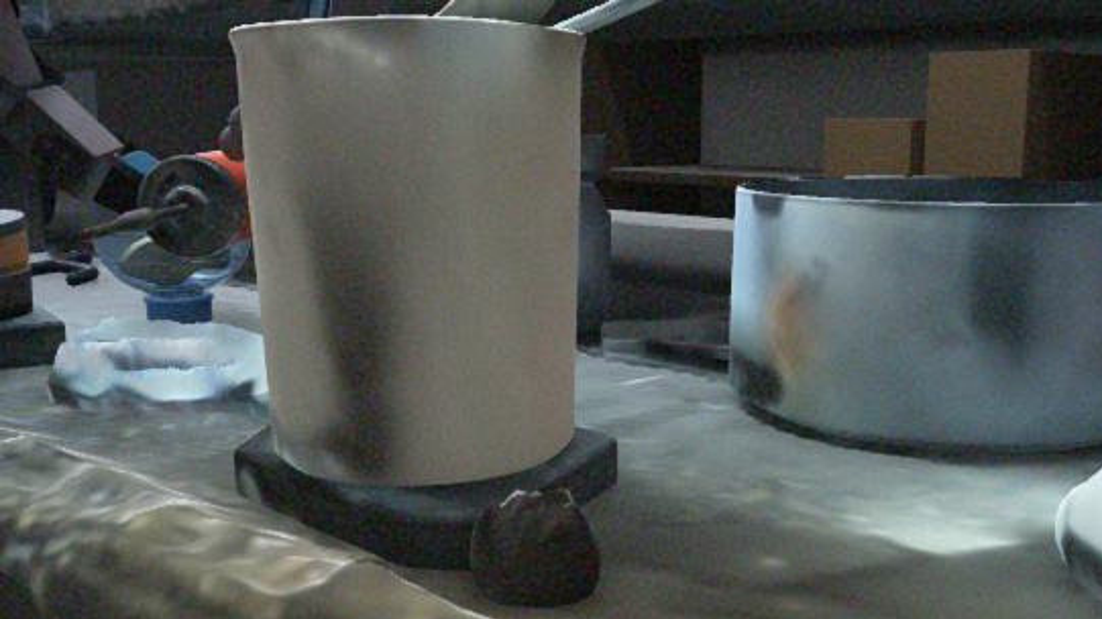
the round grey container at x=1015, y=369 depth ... 36 cm
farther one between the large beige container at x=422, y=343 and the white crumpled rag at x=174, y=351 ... the white crumpled rag
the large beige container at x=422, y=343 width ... 8 cm
